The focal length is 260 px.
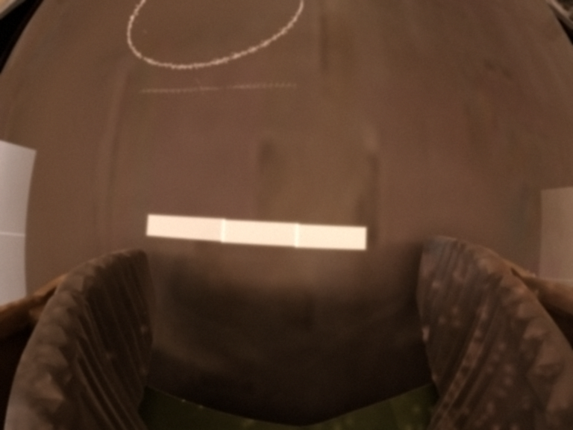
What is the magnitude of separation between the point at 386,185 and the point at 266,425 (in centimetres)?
9.9

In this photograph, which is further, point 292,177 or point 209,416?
point 292,177

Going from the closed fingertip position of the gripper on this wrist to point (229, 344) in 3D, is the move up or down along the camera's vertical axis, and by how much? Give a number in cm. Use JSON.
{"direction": "down", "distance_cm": 3.3}

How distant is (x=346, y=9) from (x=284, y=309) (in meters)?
0.155

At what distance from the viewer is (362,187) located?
100mm

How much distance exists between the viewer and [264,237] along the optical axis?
0.319ft

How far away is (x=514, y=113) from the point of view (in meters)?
0.106

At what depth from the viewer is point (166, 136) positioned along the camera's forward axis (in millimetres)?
102

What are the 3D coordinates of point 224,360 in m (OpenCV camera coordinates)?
(-0.024, 0.058, 0.091)

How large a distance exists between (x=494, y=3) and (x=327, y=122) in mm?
218

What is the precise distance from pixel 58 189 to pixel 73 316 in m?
0.121

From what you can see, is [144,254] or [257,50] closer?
[144,254]

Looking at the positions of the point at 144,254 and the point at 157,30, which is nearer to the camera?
the point at 144,254

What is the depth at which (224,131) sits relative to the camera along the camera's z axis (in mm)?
102

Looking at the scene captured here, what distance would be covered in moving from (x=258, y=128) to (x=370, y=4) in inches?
4.23

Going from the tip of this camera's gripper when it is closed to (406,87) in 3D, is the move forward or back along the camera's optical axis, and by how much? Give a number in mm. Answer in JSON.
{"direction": "forward", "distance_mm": 19}

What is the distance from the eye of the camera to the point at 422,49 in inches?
4.30

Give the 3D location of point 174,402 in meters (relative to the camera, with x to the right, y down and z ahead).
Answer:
(-0.036, 0.060, 0.064)

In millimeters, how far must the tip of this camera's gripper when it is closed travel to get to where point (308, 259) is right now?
13

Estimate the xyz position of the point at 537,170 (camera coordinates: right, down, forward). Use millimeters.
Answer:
(147, -26, 102)

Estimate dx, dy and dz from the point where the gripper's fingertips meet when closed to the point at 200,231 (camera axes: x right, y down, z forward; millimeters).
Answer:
(-34, -11, 11)

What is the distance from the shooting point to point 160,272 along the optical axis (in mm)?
95

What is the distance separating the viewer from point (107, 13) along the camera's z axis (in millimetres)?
114

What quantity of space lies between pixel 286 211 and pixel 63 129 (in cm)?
13.3

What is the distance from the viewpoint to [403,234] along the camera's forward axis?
98 millimetres
